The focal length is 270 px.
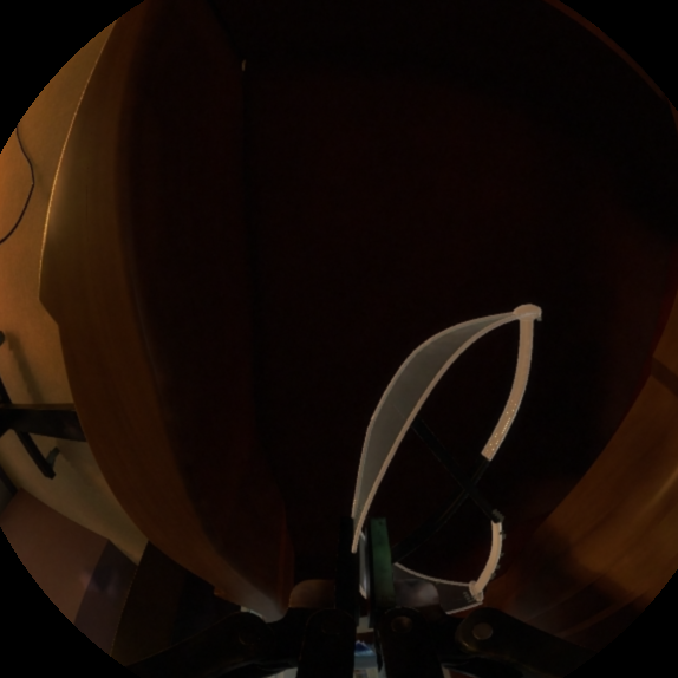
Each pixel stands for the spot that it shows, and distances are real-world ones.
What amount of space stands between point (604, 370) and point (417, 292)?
189 millimetres

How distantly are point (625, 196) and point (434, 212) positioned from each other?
16.7cm

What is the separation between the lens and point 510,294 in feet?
0.41

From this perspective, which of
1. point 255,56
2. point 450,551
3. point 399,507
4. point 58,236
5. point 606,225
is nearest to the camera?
point 58,236

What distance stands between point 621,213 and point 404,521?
30.1 centimetres

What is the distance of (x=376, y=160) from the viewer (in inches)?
4.00

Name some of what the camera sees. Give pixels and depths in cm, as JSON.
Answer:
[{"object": "eyewear", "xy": [401, 406], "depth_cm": 7.7}]

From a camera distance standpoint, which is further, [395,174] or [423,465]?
[423,465]

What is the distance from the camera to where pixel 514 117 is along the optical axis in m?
0.09

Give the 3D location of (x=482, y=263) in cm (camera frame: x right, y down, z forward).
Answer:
(7.1, -3.7, 11.9)

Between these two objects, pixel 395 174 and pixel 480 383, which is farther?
pixel 480 383

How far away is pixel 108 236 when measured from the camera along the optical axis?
3.7 cm

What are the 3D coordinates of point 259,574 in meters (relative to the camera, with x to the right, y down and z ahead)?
(-0.043, 0.120, 0.100)

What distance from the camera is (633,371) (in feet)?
0.51

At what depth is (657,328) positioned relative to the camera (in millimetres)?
135

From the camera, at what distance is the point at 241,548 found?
0.306 ft

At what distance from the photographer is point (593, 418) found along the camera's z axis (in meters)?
0.17

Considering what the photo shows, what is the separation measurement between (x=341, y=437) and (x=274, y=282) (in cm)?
9.6
